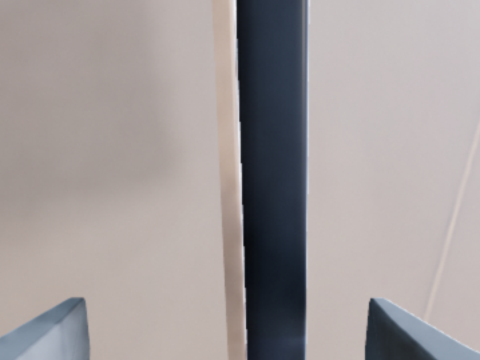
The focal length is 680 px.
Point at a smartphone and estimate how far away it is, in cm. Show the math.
Position in the image: (274, 273)
Edges: (219, 151), (307, 151)
Size in the image = 307 - 219 = 88 px
Actual size ≈ 1.5 cm
Depth = focal length * actual size / size in the image = 680 * 1.5 / 88 = 11.6 cm
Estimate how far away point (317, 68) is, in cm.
44.2
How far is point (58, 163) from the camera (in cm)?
37.7
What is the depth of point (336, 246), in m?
0.467
